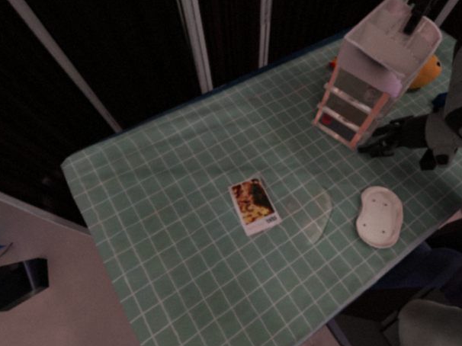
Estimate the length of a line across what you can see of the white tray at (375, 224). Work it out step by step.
Real span ~ 11.0 cm
Opposite edges: (358, 213), (402, 221)
Span in the image = sqrt((402 - 358)**2 + (221 - 213)**2) = 45 px
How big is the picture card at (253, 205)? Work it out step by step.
Real span ~ 14.2 cm
Opposite edges: (243, 180), (264, 229)
Span in the image = sqrt((264 - 243)**2 + (229 - 180)**2) = 53 px
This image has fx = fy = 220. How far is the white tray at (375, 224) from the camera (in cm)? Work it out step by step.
Distance from the camera = focal length * real span / span in the image = 220 * 11.0 / 45 = 53.8 cm
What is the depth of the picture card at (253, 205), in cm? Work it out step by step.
Distance from the camera = focal length * real span / span in the image = 220 * 14.2 / 53 = 58.9 cm
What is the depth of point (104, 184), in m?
0.557
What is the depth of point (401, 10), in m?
0.514
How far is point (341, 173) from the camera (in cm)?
60.8
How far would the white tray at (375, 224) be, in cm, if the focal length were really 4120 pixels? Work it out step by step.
Distance from the camera = focal length * real span / span in the image = 4120 * 11.0 / 45 = 1007.1 cm
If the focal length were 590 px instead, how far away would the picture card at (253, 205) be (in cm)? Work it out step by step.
Distance from the camera = focal length * real span / span in the image = 590 * 14.2 / 53 = 158.1 cm
